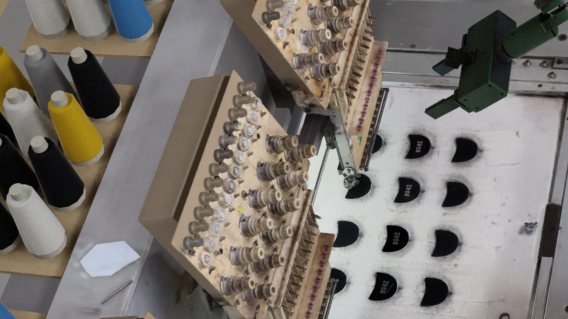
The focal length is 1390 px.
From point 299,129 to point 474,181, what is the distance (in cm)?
31.3

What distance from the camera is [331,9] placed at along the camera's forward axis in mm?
2099

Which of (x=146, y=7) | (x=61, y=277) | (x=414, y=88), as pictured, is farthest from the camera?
(x=414, y=88)

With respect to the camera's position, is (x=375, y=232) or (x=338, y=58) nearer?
(x=338, y=58)

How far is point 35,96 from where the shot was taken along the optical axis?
2.078 meters

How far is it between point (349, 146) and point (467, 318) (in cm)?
33.4

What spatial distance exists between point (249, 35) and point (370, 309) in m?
0.488

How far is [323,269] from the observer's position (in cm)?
207.2

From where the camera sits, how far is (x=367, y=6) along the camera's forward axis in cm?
223.7

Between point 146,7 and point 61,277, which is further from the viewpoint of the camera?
point 146,7

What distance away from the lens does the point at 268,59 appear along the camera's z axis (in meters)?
2.129

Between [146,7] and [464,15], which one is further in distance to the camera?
[464,15]

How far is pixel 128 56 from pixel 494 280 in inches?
26.76

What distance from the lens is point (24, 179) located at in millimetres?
1914

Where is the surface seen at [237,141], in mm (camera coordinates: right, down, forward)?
(-63, -24, 1866)

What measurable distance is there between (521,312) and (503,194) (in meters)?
0.231

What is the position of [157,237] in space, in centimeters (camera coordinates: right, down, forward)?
(-16.9, 10.4, 184.5)

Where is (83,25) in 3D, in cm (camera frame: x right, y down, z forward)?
(-30.3, -20.3, 209.9)

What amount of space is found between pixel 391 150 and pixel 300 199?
0.442 meters

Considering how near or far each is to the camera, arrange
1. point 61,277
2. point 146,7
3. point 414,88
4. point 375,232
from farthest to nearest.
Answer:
point 414,88 → point 375,232 → point 146,7 → point 61,277

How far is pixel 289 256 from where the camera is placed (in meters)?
1.963

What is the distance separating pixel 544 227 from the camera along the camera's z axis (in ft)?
7.362

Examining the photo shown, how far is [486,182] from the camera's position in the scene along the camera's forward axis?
7.663 feet
